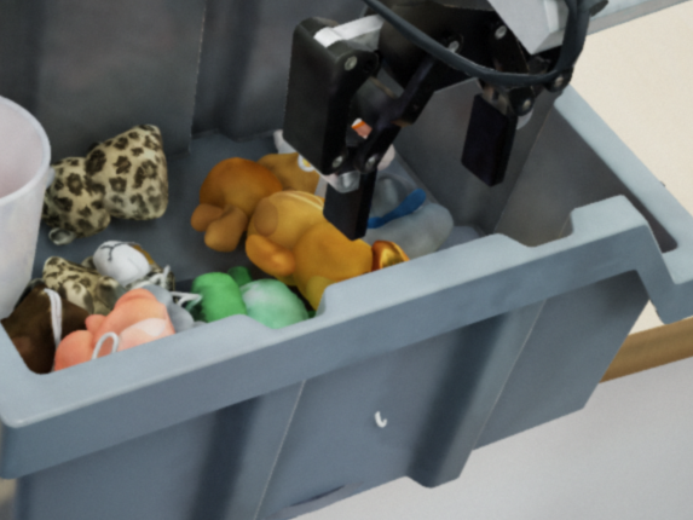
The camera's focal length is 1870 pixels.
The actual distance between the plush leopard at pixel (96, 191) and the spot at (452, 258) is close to 0.24 m.
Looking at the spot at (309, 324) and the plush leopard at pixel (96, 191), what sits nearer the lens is the spot at (309, 324).
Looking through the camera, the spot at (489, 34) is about 0.75 m away.
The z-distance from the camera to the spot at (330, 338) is 0.69 m.
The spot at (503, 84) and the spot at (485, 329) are 0.16 m apart.
